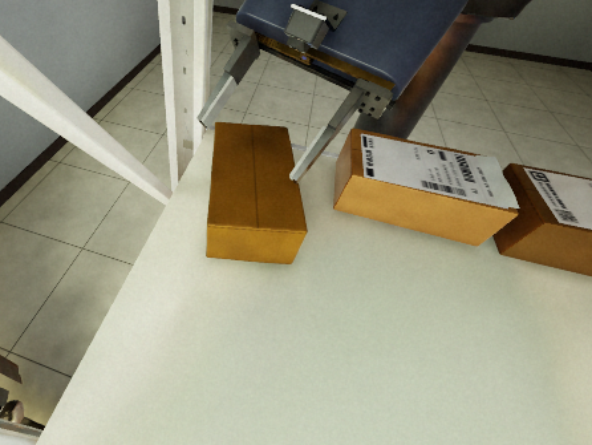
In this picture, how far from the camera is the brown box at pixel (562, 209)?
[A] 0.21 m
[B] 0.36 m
B

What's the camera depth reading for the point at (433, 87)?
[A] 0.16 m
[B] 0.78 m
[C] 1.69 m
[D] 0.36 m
B

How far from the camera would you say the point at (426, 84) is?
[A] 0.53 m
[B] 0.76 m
B

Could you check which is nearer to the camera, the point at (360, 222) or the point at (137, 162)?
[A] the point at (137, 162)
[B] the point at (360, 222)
A

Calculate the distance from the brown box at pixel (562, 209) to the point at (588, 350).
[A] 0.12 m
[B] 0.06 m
A

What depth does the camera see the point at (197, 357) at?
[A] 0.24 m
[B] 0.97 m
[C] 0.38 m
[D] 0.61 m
A

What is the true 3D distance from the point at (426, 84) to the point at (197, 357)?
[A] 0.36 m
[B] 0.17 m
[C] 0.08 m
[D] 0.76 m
D

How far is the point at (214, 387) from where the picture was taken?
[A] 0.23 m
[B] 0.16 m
A

